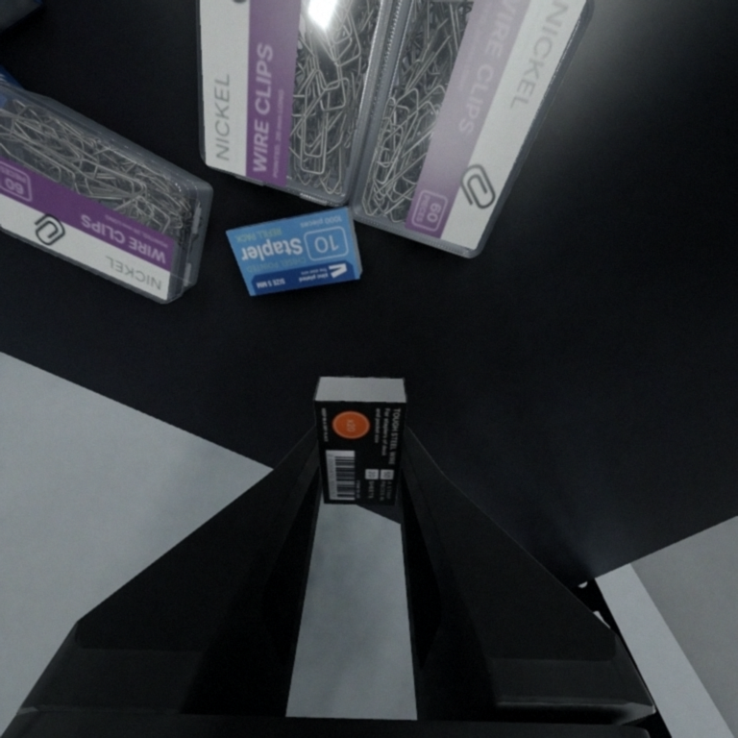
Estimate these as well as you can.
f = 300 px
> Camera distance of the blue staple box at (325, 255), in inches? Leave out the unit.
4.9
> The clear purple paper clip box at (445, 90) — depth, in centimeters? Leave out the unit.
8.7
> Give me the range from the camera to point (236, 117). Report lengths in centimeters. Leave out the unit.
9.4
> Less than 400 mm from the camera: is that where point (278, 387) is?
yes
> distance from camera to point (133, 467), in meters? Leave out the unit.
0.183
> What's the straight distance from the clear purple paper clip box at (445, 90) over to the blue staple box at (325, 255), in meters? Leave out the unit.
0.064
